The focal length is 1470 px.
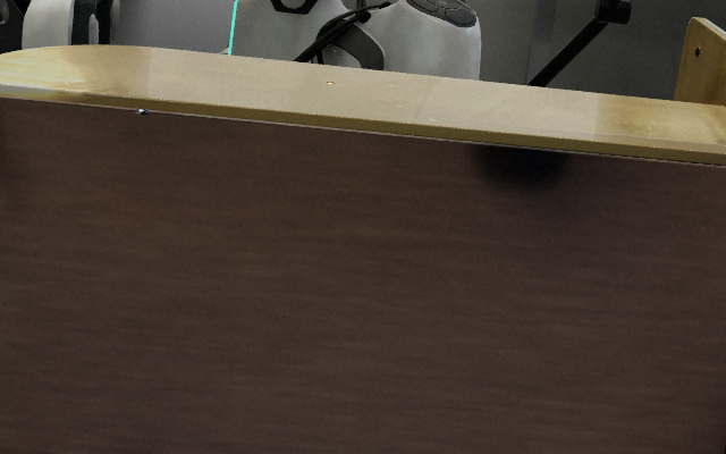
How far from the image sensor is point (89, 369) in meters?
1.08

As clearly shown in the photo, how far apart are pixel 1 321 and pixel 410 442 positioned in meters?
0.32

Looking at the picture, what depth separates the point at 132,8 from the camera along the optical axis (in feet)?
8.25

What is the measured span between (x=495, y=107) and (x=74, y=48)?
32.9 cm

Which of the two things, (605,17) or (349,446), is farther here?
(605,17)

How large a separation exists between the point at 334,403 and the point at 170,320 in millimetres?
138

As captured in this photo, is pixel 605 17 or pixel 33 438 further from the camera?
pixel 605 17

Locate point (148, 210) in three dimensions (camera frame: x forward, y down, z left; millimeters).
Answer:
(1040, -12, 153)

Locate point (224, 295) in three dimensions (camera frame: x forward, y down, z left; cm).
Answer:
(106.4, 5.0, 10.1)

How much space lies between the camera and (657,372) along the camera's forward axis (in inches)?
43.48

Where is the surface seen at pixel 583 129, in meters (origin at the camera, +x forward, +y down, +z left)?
(1.078, -0.071, -0.162)

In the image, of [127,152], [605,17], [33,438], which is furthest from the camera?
[605,17]

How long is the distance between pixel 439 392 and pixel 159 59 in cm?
33.4

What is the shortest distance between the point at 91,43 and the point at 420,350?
785mm

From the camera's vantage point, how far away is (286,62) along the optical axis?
1.17m

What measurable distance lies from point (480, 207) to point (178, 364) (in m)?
0.25

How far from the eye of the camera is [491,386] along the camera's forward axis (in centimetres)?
110.0

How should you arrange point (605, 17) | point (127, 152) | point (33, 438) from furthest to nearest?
point (605, 17) > point (33, 438) > point (127, 152)

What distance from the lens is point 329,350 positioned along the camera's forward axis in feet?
3.55

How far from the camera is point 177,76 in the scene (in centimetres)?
109.0

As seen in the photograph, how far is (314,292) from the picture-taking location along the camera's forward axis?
3.501ft

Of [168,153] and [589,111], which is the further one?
[589,111]

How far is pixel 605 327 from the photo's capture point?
3.575 feet
